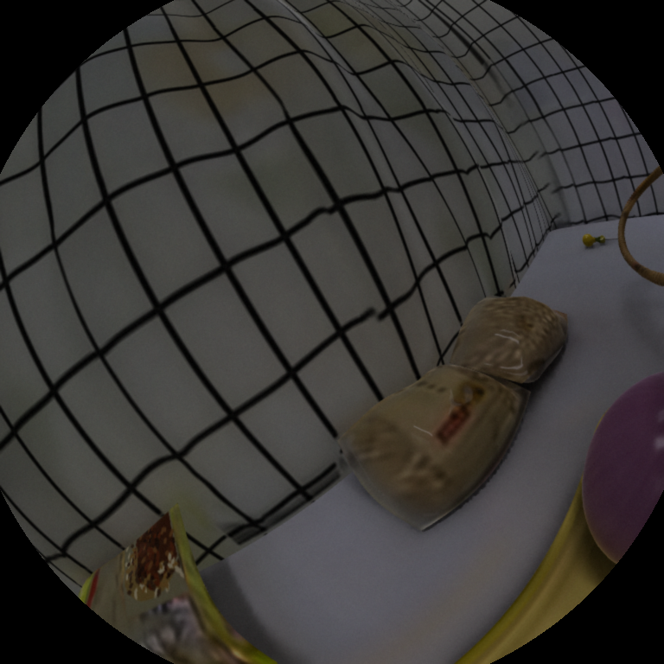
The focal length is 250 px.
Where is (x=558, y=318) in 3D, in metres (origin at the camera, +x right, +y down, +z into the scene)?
(0.193, -0.011, 0.155)

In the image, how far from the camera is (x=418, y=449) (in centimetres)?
12.1

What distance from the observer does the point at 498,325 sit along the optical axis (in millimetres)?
166

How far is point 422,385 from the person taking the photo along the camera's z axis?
161 millimetres

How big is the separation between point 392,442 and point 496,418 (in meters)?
0.064

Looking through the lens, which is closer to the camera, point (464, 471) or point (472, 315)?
point (464, 471)

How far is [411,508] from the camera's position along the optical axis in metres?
0.114

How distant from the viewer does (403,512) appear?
11.5 centimetres

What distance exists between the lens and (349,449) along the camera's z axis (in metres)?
0.164

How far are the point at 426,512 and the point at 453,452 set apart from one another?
0.122 ft

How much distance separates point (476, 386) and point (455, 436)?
36mm

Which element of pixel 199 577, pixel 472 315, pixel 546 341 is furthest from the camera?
pixel 472 315

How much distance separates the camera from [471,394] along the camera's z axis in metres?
0.131

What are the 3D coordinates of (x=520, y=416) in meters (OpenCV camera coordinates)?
(0.120, 0.054, 0.124)

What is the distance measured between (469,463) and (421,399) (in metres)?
0.051

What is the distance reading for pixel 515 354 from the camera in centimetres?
14.2

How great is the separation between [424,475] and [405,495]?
2.0 centimetres

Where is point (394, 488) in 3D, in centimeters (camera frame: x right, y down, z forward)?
(3.7, 9.4, 12.8)

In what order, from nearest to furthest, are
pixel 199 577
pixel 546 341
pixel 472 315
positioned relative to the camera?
pixel 199 577 < pixel 546 341 < pixel 472 315

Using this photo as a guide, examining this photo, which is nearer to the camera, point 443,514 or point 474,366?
point 443,514

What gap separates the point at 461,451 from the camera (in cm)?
11.1

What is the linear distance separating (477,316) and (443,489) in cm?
15.4
